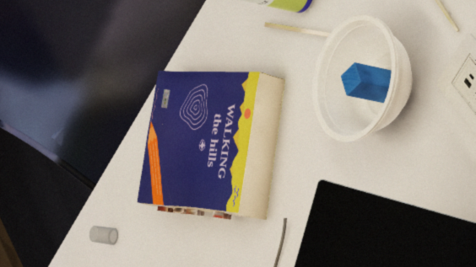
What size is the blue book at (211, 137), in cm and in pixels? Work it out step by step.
Actual size ~ 19.3 cm
Opposite edges: (201, 215), (220, 71)
Size in pixels = sqrt((220 - 201)**2 + (215 - 71)**2) = 145 px
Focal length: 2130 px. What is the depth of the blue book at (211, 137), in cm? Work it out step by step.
Depth = focal length * actual size / size in pixels = 2130 * 19.3 / 145 = 283.5 cm
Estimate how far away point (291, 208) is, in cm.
270.7
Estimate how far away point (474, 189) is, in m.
2.431
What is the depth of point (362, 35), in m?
2.590
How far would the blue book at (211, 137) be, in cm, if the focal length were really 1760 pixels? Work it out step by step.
Depth = focal length * actual size / size in pixels = 1760 * 19.3 / 145 = 234.3 cm
